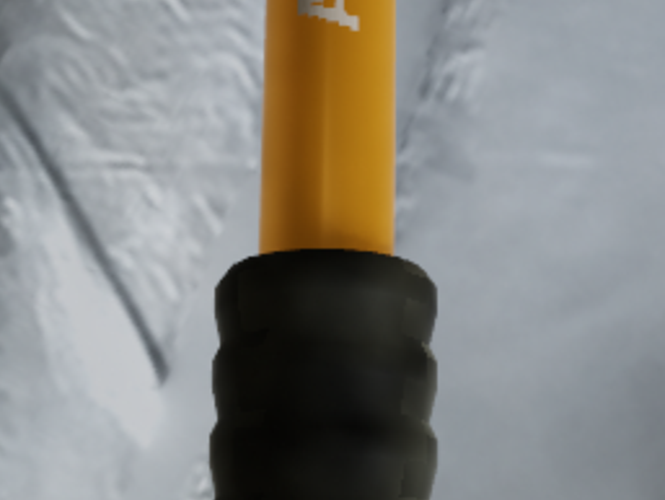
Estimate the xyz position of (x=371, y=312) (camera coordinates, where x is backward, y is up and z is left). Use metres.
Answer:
(-0.126, -0.007, -0.004)

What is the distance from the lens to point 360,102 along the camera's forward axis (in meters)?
0.137

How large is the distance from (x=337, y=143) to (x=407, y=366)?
2.8cm

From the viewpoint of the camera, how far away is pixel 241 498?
12.3cm

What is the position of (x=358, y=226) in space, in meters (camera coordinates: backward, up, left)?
(-0.133, 0.003, -0.003)

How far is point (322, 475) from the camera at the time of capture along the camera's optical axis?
120 mm

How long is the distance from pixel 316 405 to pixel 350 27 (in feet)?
0.152

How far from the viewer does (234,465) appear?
4.88 inches

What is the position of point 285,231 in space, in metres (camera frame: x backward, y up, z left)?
(-0.134, 0.002, 0.006)

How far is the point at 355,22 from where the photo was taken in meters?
0.140

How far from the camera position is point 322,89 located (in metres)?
0.137

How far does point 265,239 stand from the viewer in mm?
136

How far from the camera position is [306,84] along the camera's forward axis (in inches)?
5.42

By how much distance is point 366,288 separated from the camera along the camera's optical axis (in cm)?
12.6

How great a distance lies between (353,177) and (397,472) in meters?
0.035
